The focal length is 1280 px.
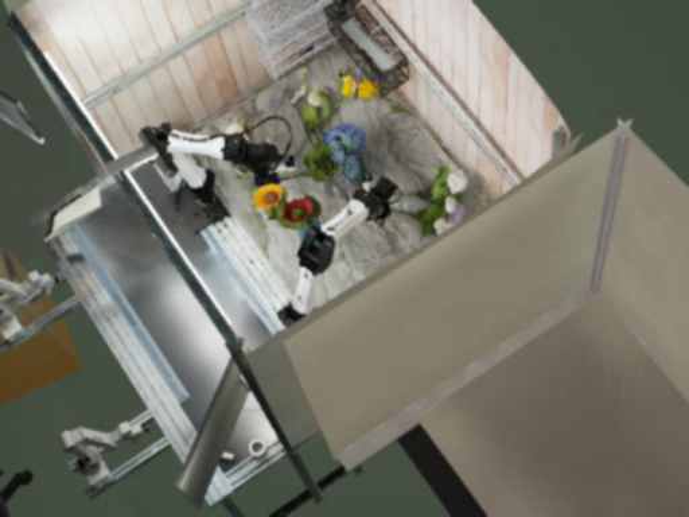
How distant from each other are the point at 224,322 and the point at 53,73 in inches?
36.22

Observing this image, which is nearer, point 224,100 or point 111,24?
point 111,24

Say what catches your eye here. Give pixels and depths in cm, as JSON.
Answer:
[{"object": "black wire basket", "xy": [378, 74], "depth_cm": 411.5}, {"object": "dusty blue flower", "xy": [337, 163], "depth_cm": 418.1}, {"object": "white wire tiered basket", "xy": [295, 32], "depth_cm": 448.9}, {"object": "orange sunflower stem", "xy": [269, 201], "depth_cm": 393.1}]

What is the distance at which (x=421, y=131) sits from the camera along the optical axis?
4448mm

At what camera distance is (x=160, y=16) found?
4066 mm

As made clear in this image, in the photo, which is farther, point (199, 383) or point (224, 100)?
point (224, 100)

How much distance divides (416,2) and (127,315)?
141.3 cm

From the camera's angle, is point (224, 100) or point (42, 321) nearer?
point (42, 321)

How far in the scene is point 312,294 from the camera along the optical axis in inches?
157.45

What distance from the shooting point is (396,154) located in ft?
14.509

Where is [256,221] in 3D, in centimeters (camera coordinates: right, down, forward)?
(-30.2, -12.7, 437.7)

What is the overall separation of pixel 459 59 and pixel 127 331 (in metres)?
1.425

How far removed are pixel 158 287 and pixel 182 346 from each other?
0.236 metres

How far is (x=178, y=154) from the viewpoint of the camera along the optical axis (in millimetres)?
4153

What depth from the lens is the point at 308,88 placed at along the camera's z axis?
4570 millimetres

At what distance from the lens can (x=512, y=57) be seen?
11.367 ft

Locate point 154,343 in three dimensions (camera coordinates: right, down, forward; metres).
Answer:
(-0.631, 0.283, 4.235)

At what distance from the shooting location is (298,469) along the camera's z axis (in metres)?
4.263
